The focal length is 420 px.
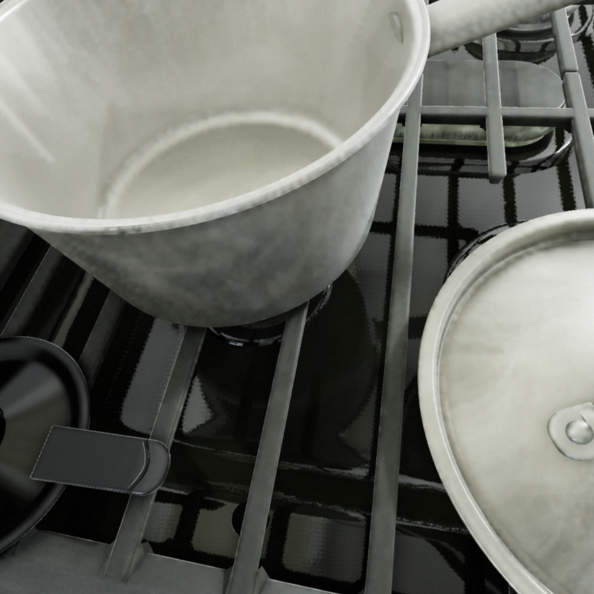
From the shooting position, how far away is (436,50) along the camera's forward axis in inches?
6.88

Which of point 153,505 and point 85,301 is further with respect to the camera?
point 85,301

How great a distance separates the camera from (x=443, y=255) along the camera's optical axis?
0.294m

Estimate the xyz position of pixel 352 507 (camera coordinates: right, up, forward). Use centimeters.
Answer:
(2.7, -10.2, 19.9)

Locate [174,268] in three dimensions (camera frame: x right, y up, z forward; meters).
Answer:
(-0.043, 0.010, 0.146)

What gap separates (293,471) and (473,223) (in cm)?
21.5

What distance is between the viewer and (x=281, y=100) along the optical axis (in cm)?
27.1

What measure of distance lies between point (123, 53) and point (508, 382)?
260mm

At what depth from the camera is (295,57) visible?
0.806 ft

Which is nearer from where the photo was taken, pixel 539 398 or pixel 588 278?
pixel 539 398

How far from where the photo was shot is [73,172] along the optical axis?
232 millimetres

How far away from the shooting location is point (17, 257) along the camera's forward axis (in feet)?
0.880

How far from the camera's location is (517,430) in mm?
160

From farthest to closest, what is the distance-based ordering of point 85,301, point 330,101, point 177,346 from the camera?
point 85,301
point 177,346
point 330,101

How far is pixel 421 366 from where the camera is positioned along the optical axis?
0.176 metres

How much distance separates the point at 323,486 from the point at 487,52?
1.027ft

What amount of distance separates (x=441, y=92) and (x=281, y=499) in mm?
320

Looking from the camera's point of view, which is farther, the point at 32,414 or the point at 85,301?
the point at 85,301

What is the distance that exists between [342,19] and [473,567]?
10.41 inches

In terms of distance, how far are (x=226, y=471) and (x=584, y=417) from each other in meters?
0.168

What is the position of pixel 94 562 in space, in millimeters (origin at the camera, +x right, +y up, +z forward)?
(-81, -107, 167)

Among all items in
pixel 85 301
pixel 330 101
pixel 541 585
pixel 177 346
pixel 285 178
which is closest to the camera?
pixel 285 178

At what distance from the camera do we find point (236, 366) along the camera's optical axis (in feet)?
0.881
